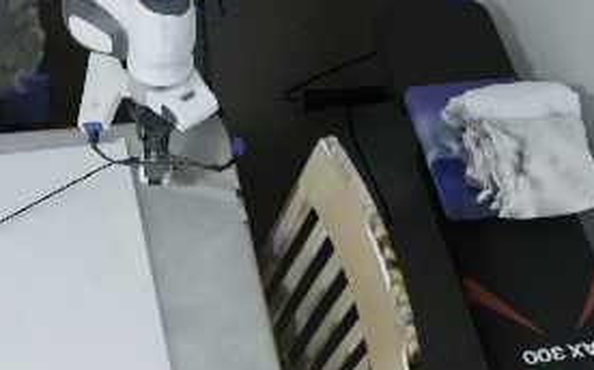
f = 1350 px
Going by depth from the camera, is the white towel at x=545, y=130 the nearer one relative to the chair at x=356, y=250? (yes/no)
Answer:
No.
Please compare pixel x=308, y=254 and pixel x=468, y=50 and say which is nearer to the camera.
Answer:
Pixel x=308, y=254 is the nearer one.
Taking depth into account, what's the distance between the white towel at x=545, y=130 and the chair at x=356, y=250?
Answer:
It's about 0.73 m.
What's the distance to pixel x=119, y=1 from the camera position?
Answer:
1.73 m from the camera.
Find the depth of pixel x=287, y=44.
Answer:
Somewhere near 3.44 m.
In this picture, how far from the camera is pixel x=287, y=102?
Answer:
3.31 m, roughly.
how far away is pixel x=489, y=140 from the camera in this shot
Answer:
Looks like 2.52 m.
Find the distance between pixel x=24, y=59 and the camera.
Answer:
2.30 m or so.
